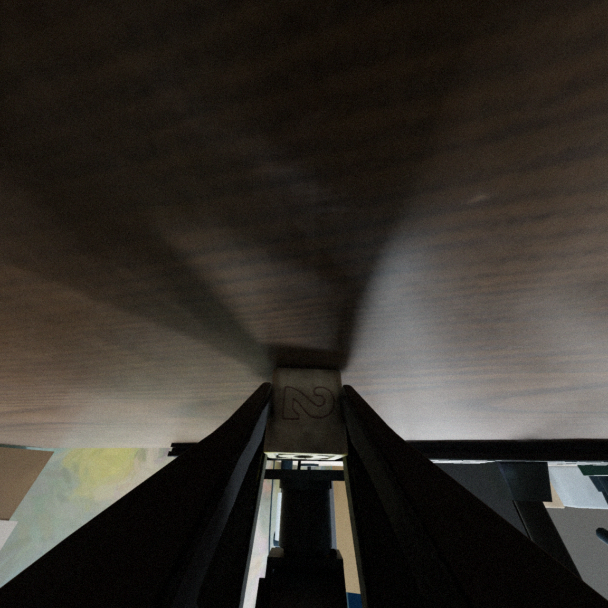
Q: distance from camera to the cube at pixel (310,434)? Answer in a sentence.
A: The cube at pixel (310,434) appears at a camera distance of 7.5 cm.
Q: Guess how far the point at (537,511) is from the lens. Answer in a sentence.
A: From the viewpoint of this photo, the point at (537,511) is 22.0 cm away.
Q: Which of these two is further from the camera: the point at (192,315), the point at (21,191)? Answer in a sentence.
A: Measured from the camera, the farther of the point at (192,315) and the point at (21,191) is the point at (192,315).
